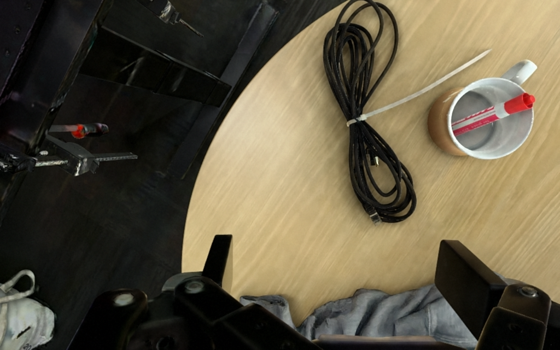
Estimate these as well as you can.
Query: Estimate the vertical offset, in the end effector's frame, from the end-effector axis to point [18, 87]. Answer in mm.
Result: up by 55
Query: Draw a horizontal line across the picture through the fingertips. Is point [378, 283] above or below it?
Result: below
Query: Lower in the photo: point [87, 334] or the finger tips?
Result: point [87, 334]
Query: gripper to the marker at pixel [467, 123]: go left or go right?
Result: right
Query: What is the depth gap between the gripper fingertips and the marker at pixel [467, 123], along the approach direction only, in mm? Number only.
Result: 309
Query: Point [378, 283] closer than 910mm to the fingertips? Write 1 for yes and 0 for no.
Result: 1
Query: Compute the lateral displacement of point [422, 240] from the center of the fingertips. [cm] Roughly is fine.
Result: right by 19
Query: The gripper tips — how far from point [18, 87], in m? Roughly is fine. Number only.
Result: 0.38
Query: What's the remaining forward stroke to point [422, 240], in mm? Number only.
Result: 337
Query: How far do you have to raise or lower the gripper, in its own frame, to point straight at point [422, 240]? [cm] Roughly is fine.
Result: down by 16
